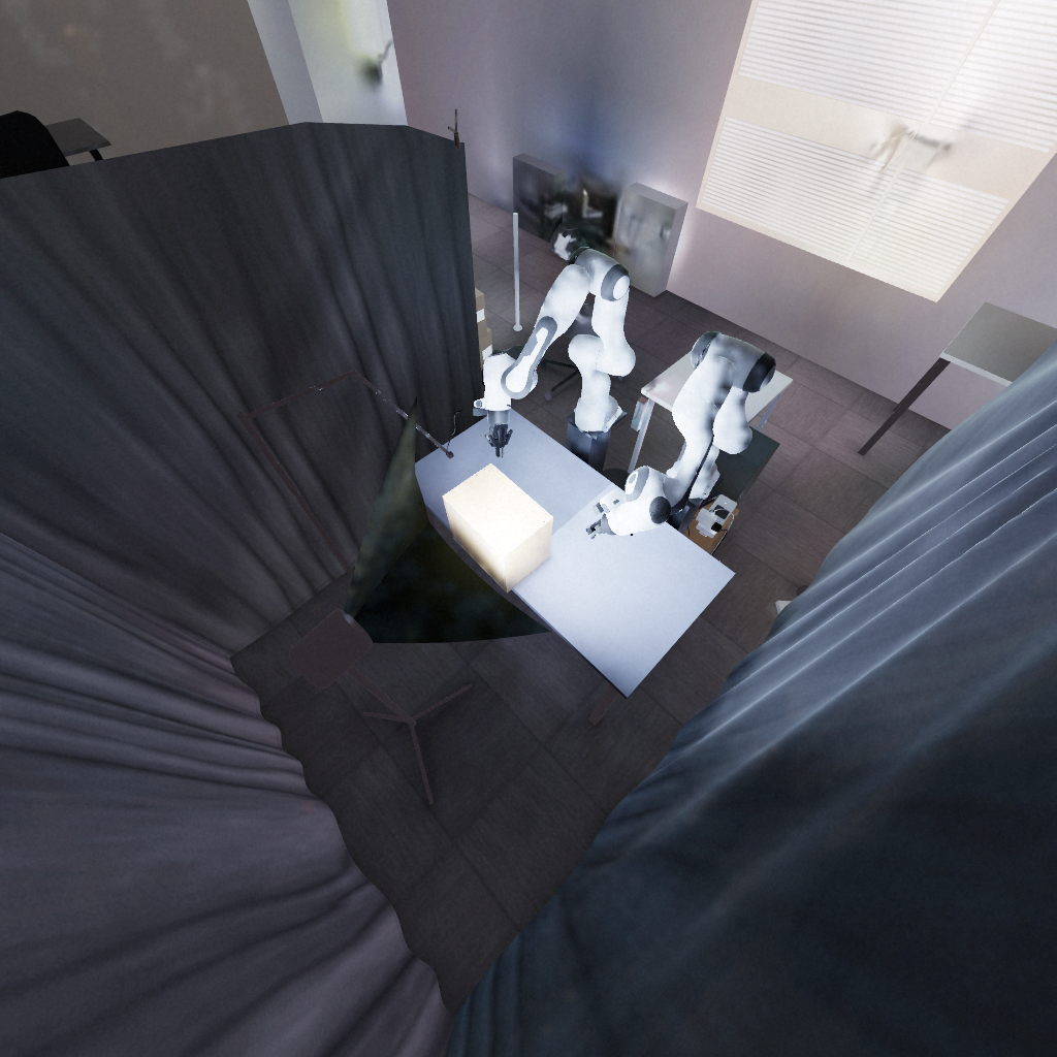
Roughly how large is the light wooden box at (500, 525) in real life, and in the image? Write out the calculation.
True span ≈ 39.4 cm
Endpoints: (459, 484), (540, 565)
Span in pixels = √((540 - 459)² + (565 - 484)²) = 115 px
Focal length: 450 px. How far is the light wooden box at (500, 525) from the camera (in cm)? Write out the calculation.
Distance = focal length × true span / span in pixels = 450 × 39.4 / 115 = 154.2 cm
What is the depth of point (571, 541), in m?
1.668
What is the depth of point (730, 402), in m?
1.357
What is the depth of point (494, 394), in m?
1.515
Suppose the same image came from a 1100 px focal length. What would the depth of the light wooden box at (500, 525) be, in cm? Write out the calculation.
Distance = focal length × true span / span in pixels = 1100 × 39.4 / 115 = 376.9 cm
